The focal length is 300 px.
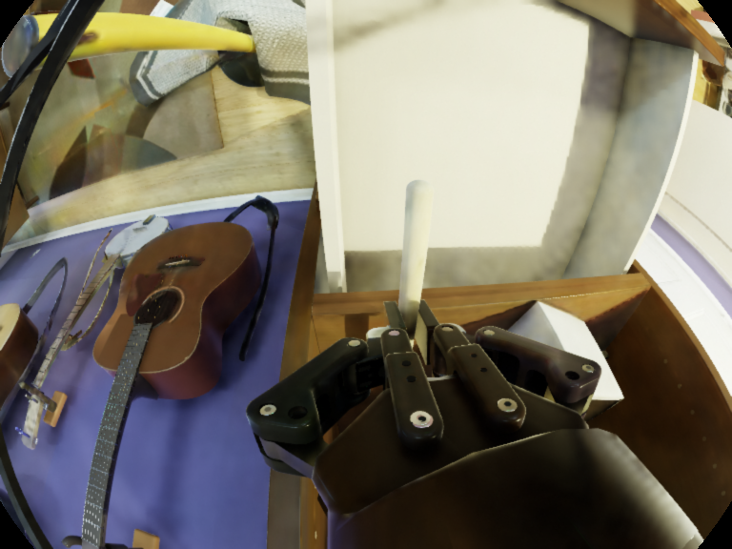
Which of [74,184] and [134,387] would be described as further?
[74,184]

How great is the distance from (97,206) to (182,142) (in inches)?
29.71

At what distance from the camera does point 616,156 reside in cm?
22.3

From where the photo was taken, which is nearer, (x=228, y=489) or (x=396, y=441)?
(x=396, y=441)

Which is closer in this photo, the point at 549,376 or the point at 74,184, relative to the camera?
the point at 549,376

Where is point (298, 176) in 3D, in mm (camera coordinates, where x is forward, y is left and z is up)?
(1234, 295, 429)

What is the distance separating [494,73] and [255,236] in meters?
0.967

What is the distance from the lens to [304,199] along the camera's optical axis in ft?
4.005

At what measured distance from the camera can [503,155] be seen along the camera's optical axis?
9.52 inches

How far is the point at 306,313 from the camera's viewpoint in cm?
19.6

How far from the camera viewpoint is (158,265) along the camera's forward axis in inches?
23.97

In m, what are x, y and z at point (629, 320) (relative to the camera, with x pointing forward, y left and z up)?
(0.240, -0.299, -0.052)

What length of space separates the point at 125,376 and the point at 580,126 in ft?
2.415

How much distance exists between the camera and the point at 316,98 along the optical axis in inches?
5.34

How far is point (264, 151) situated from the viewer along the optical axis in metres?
1.139

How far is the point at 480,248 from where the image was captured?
311mm

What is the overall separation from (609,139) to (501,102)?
0.486ft
